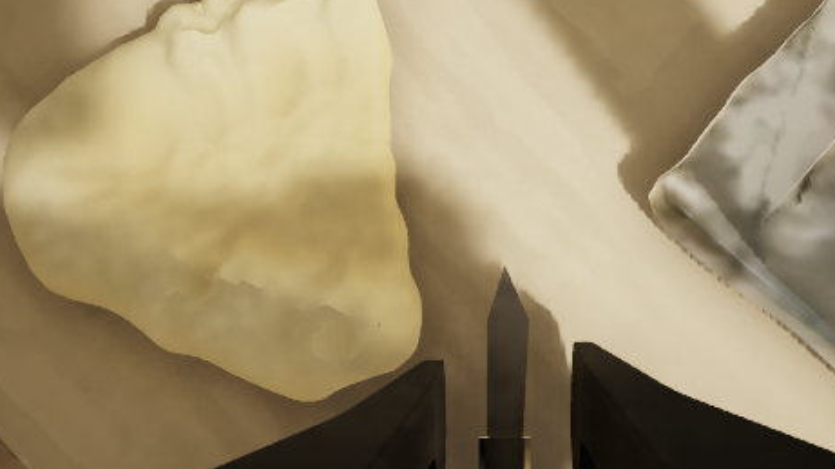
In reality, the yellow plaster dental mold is 0.053 meters wide.
